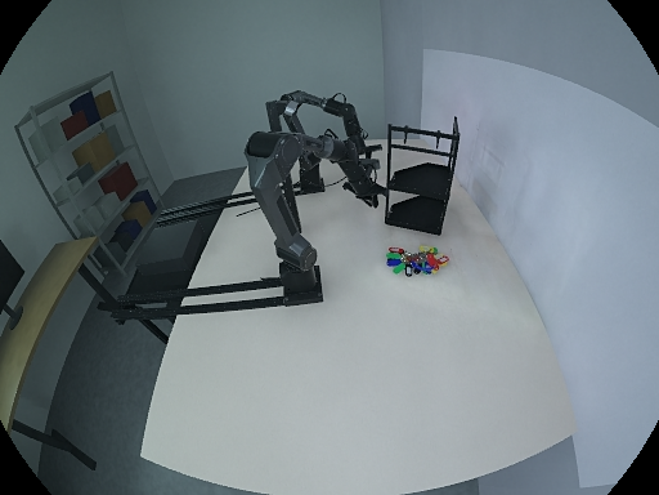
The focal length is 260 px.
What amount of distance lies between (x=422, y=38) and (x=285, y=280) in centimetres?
162.7

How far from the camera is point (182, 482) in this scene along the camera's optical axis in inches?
30.80

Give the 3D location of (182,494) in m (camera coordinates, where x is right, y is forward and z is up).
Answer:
(-0.776, 0.730, -1.297)

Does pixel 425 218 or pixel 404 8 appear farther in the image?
pixel 404 8

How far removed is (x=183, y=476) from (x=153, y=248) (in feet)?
3.997

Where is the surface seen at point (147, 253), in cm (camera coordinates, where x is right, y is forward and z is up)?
(-75.8, 88.0, -2.4)

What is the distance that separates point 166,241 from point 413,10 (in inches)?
78.56

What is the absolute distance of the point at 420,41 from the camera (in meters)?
1.203

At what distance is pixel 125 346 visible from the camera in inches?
55.19

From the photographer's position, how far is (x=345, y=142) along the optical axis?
630mm

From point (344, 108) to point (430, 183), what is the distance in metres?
0.406

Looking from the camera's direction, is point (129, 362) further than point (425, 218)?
Yes

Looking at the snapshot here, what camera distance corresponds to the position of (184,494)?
0.733 metres

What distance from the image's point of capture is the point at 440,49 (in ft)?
3.214

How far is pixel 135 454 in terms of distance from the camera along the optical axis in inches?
33.37

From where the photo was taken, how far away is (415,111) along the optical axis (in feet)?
5.378

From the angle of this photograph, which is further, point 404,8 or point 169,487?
point 404,8

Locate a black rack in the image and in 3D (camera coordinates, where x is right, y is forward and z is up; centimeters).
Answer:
(421, 215), at (36.1, 95.6, 12.4)
